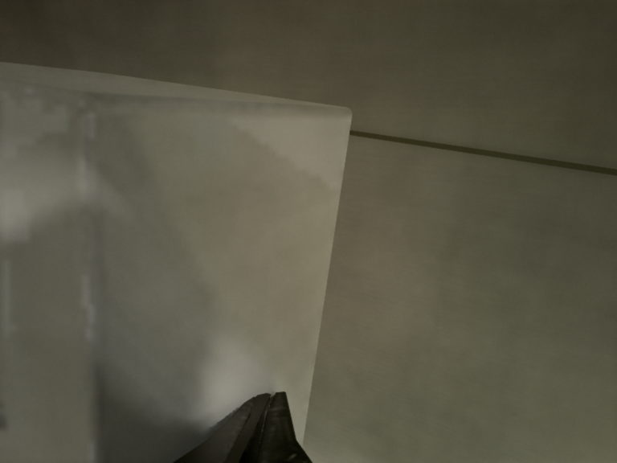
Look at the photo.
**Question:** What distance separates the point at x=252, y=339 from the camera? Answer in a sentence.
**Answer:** The camera sees the point at x=252, y=339 at a depth of 10.3 centimetres.

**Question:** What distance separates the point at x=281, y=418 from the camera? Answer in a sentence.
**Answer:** The camera sees the point at x=281, y=418 at a depth of 9.5 centimetres.

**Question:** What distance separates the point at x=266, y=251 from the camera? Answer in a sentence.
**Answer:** The camera sees the point at x=266, y=251 at a depth of 9.9 centimetres.

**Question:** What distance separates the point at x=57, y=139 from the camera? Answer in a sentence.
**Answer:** The camera sees the point at x=57, y=139 at a depth of 5.3 centimetres.

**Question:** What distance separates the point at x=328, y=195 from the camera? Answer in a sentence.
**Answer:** The camera sees the point at x=328, y=195 at a depth of 12.4 centimetres.

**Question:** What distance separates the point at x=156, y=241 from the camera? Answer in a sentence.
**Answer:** The camera sees the point at x=156, y=241 at a depth of 6.6 centimetres.

